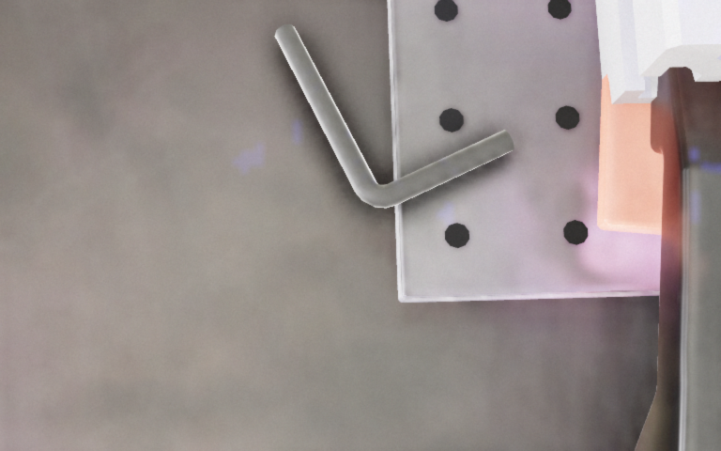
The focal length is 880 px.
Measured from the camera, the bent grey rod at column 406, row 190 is 7.0 inches away.
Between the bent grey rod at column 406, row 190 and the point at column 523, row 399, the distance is 2.1 inches.
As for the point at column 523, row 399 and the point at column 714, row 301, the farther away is the point at column 523, row 399.
